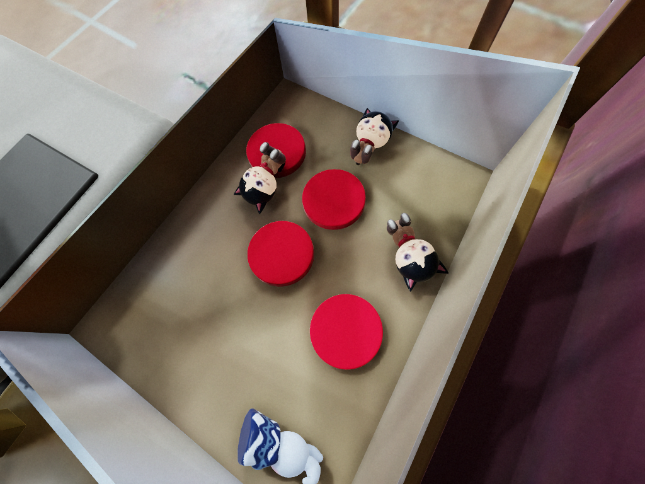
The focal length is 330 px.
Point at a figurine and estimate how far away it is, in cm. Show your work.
Location: (254, 181)
Edges: (248, 202), (279, 150)
Size in the image = sqrt((279 - 248)^2 + (202 - 150)^2) = 61 px
Actual size: about 4.2 cm
Depth = focal length * actual size / size in the image = 330 * 4.2 / 61 = 22.7 cm
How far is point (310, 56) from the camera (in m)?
0.243
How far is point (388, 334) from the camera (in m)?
0.205
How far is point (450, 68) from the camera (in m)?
0.188
